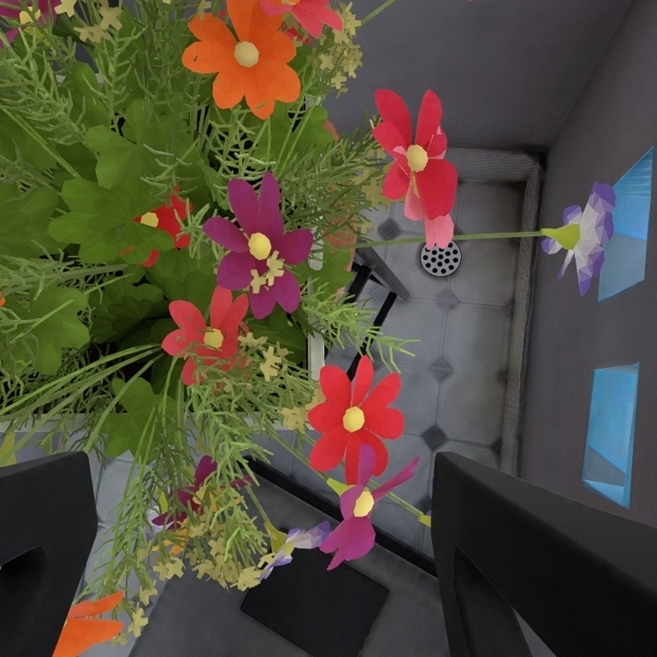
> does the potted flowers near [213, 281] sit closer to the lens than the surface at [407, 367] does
yep
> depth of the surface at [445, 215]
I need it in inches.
The camera is 5.7 in from the surface at [445, 215].
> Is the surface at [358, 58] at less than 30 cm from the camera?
yep
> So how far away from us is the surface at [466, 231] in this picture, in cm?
Maybe 110.4 cm.
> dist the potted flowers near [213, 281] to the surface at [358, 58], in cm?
Roughly 10.6 cm.
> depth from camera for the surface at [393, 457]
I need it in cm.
Somewhere near 107.0 cm.
